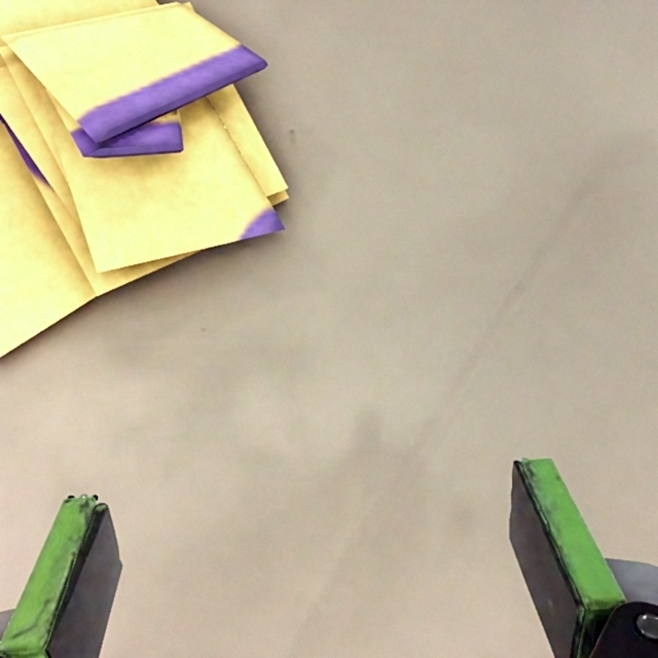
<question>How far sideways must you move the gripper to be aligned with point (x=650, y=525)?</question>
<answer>right by 16.6 cm</answer>
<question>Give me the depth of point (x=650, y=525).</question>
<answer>32.8 cm</answer>
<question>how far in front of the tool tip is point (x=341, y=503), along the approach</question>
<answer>10.9 cm</answer>
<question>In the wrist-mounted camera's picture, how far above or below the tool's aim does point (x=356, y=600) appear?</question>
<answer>down by 14.1 cm</answer>
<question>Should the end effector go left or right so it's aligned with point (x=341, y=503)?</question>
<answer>right</answer>
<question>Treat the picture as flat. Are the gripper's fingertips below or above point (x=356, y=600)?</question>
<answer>above</answer>
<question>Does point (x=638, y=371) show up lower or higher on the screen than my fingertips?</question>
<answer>higher</answer>
